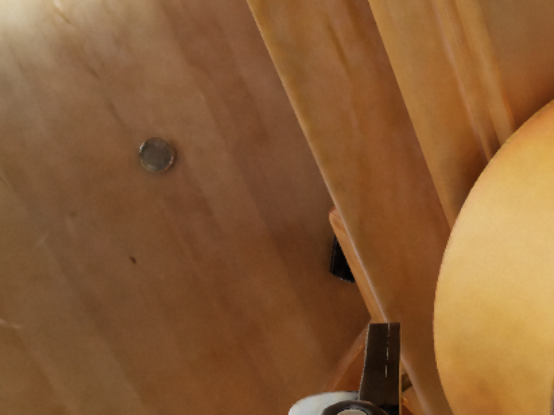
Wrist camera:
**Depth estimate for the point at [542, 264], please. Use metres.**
0.15 metres

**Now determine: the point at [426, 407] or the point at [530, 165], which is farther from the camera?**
The point at [426, 407]

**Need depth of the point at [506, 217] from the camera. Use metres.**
0.16 metres

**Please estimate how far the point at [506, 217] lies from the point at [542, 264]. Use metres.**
0.02 metres

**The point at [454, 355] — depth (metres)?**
0.18 metres

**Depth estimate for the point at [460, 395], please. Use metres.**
0.18 metres

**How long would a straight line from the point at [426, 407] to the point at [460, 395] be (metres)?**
0.08 metres

